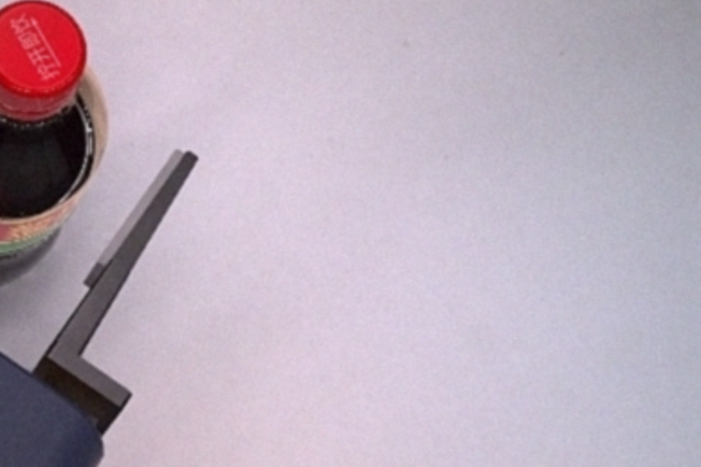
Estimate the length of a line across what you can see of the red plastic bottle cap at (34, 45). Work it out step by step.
Real span ≈ 3.1 cm
Opposite edges: (14, 107), (49, 1)
Apparent span = √((49 - 14)² + (107 - 1)²) = 112 px
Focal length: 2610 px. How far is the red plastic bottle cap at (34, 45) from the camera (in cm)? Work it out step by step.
Distance from the camera = focal length × real span / apparent span = 2610 × 3.1 / 112 = 72.2 cm
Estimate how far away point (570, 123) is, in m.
0.924
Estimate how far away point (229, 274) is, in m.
0.886
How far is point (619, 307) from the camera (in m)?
0.909
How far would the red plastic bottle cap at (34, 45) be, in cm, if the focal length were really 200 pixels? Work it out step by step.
Distance from the camera = focal length × real span / apparent span = 200 × 3.1 / 112 = 5.5 cm
